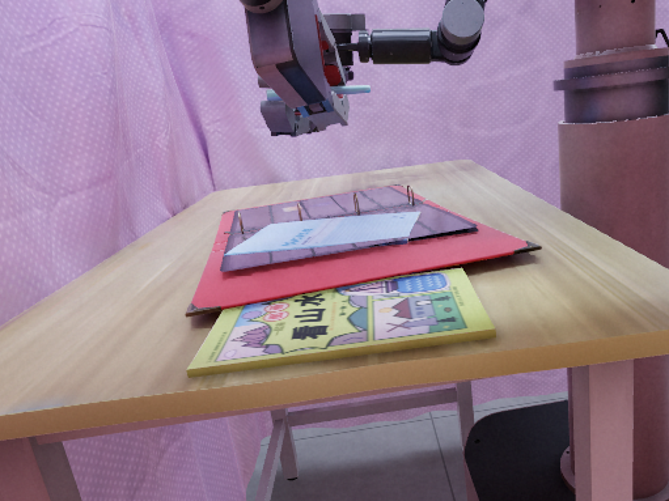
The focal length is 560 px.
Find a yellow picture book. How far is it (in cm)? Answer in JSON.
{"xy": [461, 313], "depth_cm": 41.2}
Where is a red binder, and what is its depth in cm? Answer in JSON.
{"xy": [305, 267], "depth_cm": 56.1}
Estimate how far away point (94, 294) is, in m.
0.590
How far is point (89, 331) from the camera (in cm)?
48.5
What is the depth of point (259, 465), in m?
1.500
